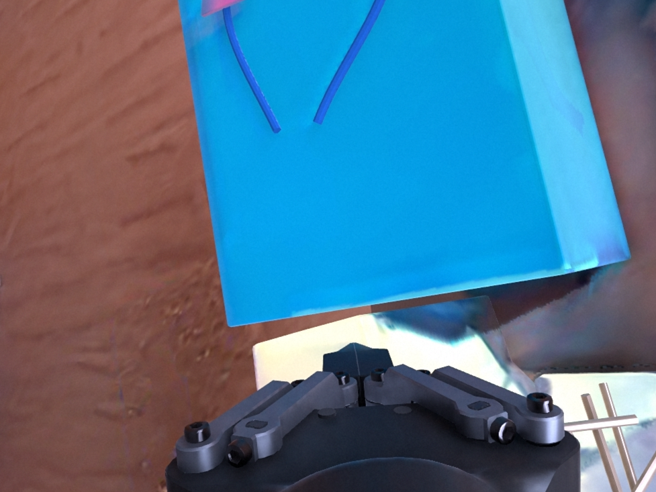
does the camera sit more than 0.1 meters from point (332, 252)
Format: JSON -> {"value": true}
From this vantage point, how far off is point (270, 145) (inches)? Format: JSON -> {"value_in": 12.5}
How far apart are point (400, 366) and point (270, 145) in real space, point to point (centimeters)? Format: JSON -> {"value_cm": 20.2}
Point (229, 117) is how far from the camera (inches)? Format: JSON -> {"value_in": 13.5}
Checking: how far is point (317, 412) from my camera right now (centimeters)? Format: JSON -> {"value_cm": 13.7}
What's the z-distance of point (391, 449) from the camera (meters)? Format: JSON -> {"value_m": 0.117}
